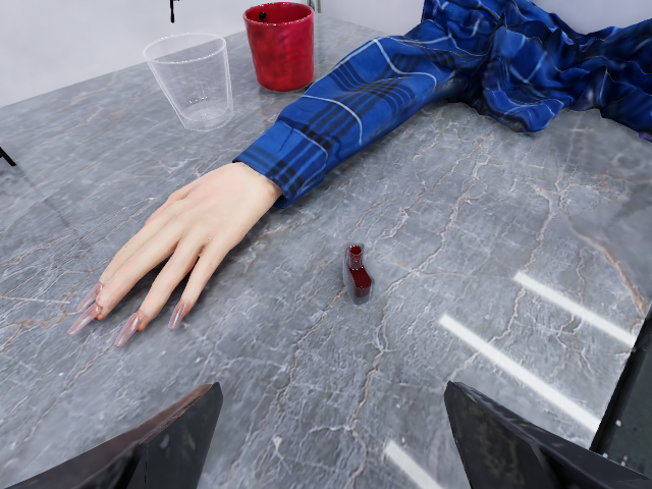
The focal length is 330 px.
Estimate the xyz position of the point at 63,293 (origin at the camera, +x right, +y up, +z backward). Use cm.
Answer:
(-20.3, -3.8, -25.2)

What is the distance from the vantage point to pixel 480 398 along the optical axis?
0.10 metres

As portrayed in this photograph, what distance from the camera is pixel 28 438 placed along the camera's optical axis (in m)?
0.19

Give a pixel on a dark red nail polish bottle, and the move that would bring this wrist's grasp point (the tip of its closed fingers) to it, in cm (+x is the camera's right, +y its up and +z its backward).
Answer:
(355,273), offset (1.8, 2.8, -11.2)

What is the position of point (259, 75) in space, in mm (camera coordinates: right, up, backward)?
(-91, 230, -443)

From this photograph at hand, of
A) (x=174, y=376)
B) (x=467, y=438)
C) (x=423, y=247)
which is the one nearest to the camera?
(x=467, y=438)

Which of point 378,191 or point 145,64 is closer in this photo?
point 378,191

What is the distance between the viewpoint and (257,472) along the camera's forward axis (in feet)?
0.58

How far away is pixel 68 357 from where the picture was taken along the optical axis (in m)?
0.22

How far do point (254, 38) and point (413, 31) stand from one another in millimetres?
206

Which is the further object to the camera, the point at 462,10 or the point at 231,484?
the point at 462,10

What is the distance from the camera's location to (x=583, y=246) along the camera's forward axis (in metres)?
0.27

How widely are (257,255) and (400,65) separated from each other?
0.28 metres

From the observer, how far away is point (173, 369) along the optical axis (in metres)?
0.21

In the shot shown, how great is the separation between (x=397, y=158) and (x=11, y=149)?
44.6 cm

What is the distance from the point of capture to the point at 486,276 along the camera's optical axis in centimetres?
25.4

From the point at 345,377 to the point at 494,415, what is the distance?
0.13 m

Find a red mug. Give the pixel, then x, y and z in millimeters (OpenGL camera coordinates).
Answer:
[272, 59], at (-68, 235, -414)

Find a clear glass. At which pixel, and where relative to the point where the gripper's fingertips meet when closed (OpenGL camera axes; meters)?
(179,56), offset (-0.175, 0.271, -0.271)

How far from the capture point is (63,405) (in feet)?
0.66
